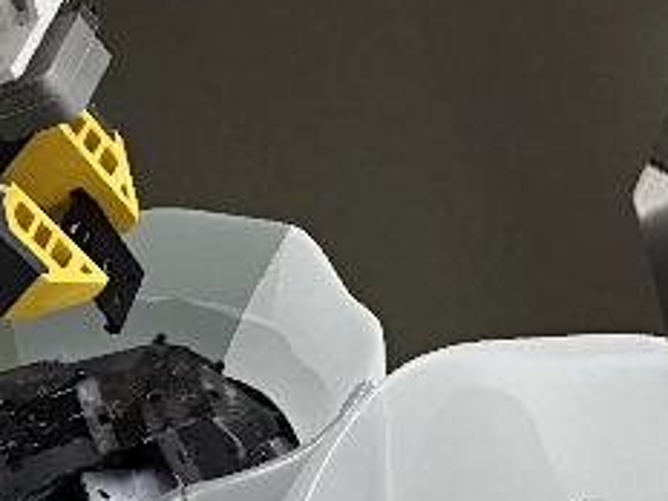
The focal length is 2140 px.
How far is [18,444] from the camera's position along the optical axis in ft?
3.14

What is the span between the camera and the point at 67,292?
0.89 m

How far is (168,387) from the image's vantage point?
3.133 ft

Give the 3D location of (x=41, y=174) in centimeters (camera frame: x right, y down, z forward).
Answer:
(-12.4, -3.3, 92.4)

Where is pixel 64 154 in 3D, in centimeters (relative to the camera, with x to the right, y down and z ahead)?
(-11.3, -4.1, 91.2)

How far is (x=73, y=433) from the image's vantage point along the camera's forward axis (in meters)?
0.96

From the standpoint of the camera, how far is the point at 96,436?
949 mm

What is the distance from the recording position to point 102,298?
91.7 cm

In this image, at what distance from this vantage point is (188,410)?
3.109 ft

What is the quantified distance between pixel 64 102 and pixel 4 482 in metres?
0.20

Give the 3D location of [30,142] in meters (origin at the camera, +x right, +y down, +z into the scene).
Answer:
(-0.127, -0.046, 0.914)

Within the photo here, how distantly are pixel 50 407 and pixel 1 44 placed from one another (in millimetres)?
207

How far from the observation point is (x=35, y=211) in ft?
2.87

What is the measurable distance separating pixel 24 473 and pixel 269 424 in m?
0.11

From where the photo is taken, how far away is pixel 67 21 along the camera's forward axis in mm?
839
